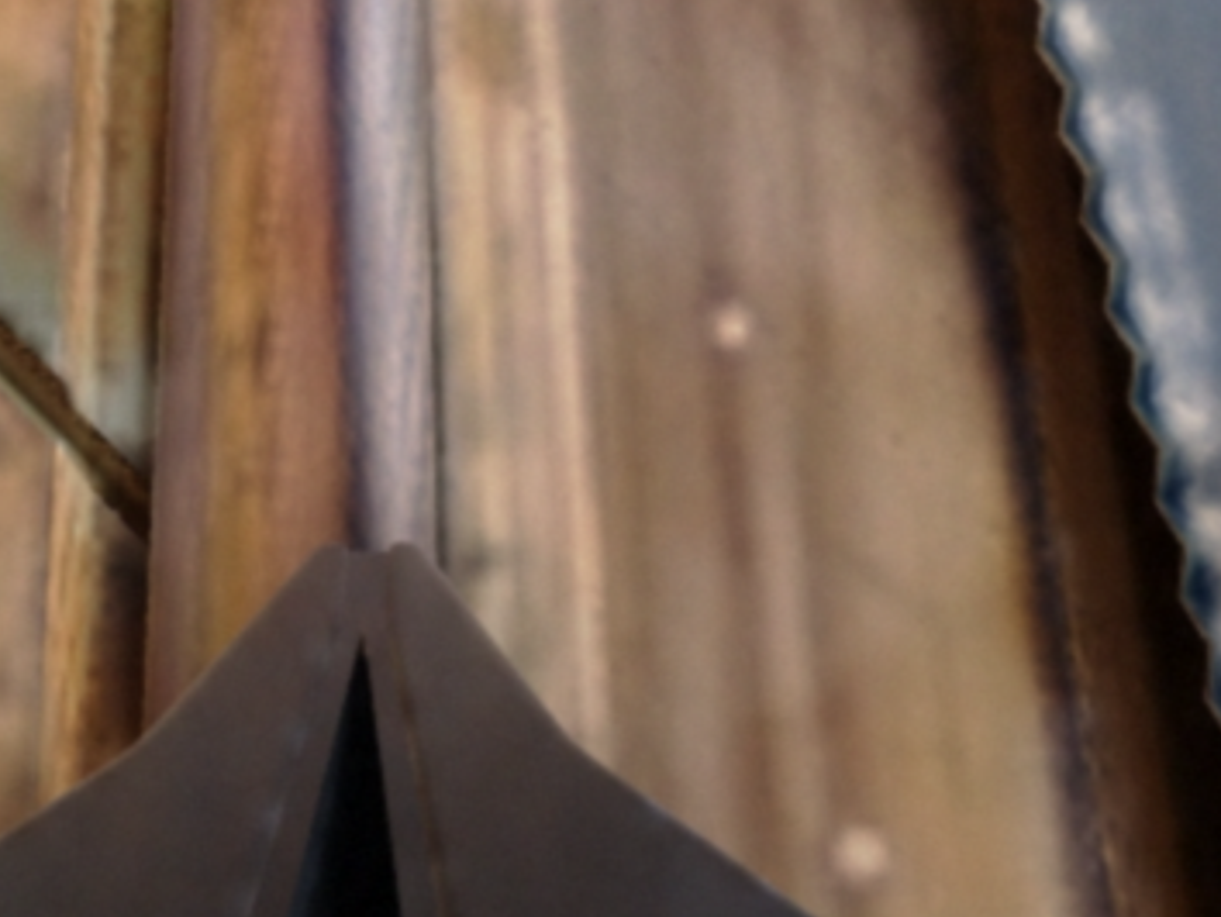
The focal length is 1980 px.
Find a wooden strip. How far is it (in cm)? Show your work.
Position in the image: (322, 81)
Edge pixels: (162, 243), (431, 254)
Size in the image = √((431 − 162)² + (254 − 243)²) = 269 px
True size ≈ 1.7 cm
Depth = focal length × true size / size in the image = 1980 × 1.7 / 269 = 12.5 cm
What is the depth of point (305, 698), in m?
0.072
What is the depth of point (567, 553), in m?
0.115
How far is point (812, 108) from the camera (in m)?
0.125
